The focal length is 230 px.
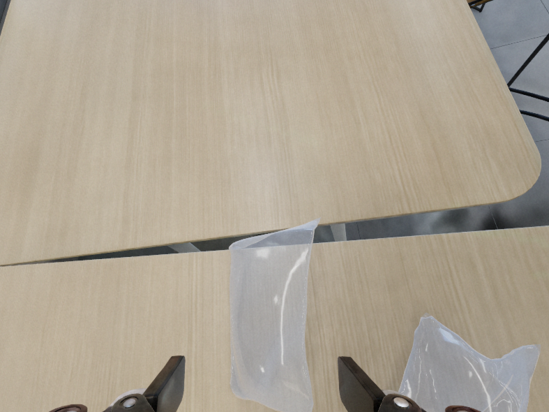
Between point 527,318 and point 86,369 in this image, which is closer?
point 527,318

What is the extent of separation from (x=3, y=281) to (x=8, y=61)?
51.7 cm

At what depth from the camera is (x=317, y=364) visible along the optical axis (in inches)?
9.06

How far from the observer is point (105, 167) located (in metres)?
0.343

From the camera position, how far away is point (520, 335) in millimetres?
219

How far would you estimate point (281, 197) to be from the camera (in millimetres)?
288

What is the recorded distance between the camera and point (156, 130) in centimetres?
34.8

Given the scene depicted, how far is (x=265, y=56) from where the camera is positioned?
355mm

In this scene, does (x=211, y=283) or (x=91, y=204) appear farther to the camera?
(x=91, y=204)

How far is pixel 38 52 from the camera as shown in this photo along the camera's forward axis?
1.512 ft

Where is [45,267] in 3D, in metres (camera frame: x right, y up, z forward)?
(-0.353, -0.095, 0.309)

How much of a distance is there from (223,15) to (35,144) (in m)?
0.417

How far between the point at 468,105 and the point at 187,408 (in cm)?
46.6

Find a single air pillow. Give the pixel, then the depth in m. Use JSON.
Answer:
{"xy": [266, 383], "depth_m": 0.172}

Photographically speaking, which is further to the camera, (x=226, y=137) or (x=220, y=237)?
(x=226, y=137)

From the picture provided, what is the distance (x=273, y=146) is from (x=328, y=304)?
0.205m

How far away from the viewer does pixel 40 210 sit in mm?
339

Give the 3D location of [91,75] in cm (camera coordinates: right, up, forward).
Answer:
(-35.5, 25.0, 41.0)
